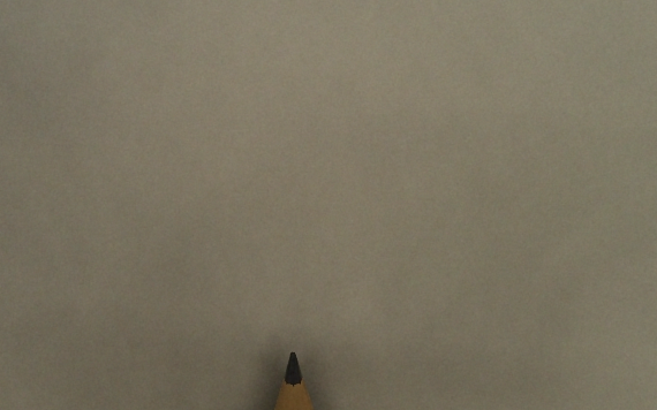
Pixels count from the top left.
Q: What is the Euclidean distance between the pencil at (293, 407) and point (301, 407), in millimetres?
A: Approx. 1 millimetre.
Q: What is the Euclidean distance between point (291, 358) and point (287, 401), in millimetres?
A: Approx. 6 millimetres.
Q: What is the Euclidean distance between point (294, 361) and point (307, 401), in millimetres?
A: Approx. 7 millimetres.
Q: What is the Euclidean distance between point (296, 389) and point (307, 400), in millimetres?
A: Approx. 3 millimetres.
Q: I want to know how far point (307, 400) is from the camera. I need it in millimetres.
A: Approx. 89 millimetres.
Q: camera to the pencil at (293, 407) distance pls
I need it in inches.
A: Approx. 3.5 inches.
